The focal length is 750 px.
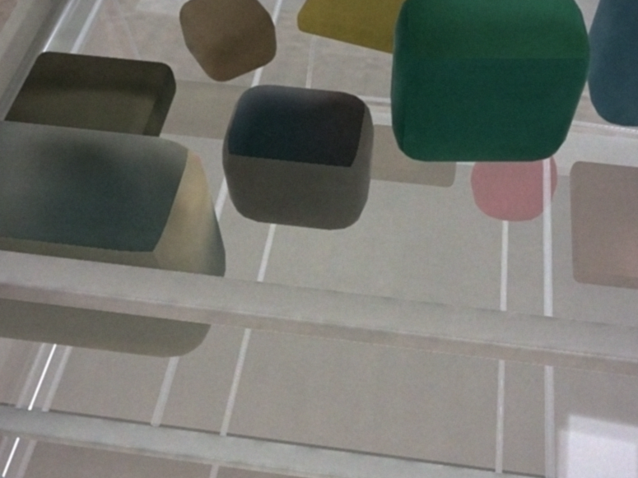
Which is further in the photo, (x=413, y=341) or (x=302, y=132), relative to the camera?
(x=302, y=132)

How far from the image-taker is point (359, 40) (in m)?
0.194

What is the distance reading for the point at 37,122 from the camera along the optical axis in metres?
0.171

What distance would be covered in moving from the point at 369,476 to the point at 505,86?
0.080 metres

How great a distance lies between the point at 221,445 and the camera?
141mm

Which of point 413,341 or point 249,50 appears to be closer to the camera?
point 413,341

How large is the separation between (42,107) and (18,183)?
0.060 metres

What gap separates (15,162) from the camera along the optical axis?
0.402 ft

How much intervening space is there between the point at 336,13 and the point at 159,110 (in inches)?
2.14

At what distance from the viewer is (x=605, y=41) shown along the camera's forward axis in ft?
0.539

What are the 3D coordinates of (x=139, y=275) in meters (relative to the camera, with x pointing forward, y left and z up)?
(0.092, 0.022, -0.004)

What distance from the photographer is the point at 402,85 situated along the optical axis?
0.153m

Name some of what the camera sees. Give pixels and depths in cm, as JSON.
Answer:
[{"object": "green rounded block", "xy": [450, 65], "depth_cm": 14.5}, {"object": "dark toy block", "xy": [315, 136], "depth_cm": 14.5}, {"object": "brown toy block", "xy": [212, 31], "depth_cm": 17.8}]

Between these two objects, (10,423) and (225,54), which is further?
(225,54)

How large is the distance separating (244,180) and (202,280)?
2.36 inches

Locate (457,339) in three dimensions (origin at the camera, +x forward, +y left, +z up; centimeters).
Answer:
(8.6, -1.6, -1.2)

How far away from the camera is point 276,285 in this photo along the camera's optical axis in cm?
9.0

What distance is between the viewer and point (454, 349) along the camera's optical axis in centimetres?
8.8
